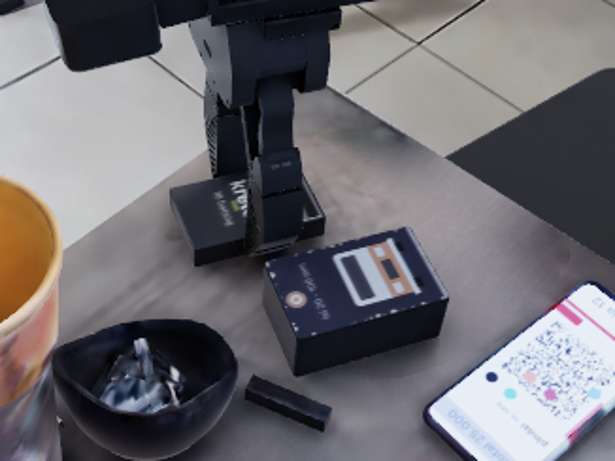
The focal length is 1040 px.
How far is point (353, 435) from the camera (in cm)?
58.5
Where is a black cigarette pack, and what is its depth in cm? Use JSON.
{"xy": [204, 204], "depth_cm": 66.2}
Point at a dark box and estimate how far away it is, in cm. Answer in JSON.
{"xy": [323, 352], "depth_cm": 59.4}
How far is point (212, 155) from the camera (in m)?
0.682
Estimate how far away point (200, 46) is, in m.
0.573
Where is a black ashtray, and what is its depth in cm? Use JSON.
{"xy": [99, 380], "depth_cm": 57.1}
